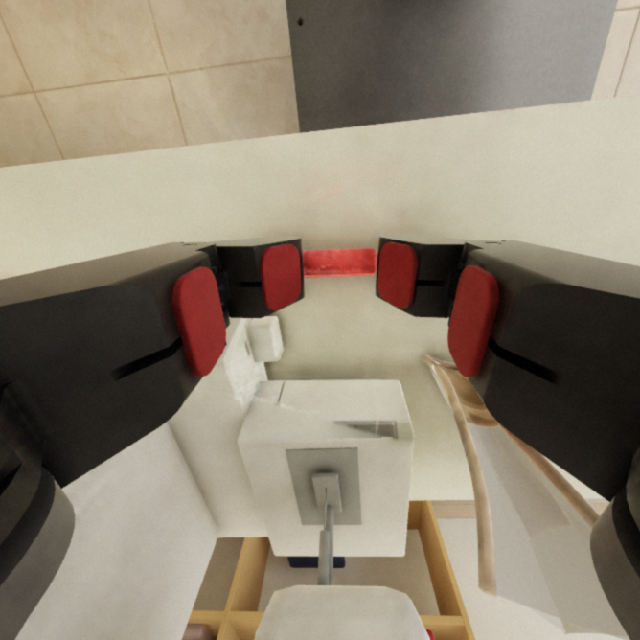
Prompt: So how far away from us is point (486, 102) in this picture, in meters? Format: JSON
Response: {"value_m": 0.387}

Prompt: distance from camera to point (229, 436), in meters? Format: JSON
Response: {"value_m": 0.198}

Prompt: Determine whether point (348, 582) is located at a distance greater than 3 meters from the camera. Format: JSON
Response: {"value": false}

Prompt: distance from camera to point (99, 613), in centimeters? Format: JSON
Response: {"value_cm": 13.8}

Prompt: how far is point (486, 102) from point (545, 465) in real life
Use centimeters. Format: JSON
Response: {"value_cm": 56.5}

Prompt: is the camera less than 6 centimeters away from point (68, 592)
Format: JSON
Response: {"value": false}

